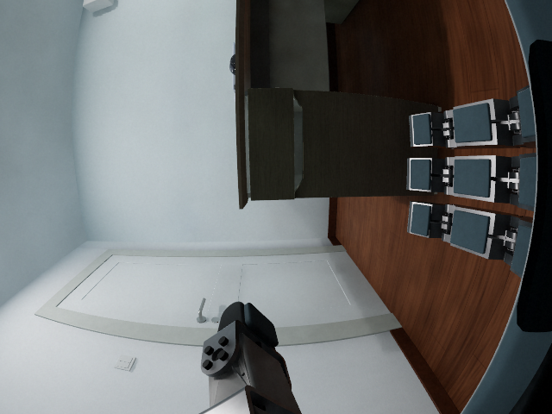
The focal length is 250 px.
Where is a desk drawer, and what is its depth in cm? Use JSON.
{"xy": [264, 136], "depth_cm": 68.9}
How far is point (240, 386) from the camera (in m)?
0.064
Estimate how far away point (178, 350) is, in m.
0.928
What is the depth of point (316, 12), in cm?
111.0
